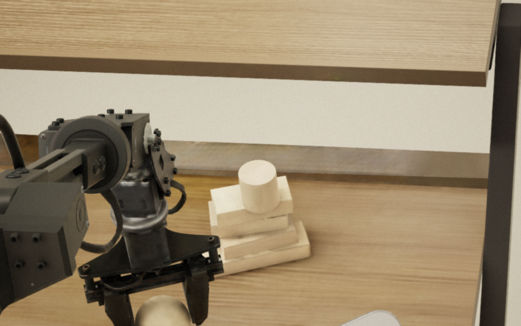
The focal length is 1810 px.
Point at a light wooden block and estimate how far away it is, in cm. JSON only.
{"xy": [280, 237], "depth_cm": 142.2}
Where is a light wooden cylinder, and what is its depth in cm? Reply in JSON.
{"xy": [261, 200], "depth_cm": 138.8}
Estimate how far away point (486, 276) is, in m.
1.419
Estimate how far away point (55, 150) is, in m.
1.142
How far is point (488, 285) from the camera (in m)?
1.418
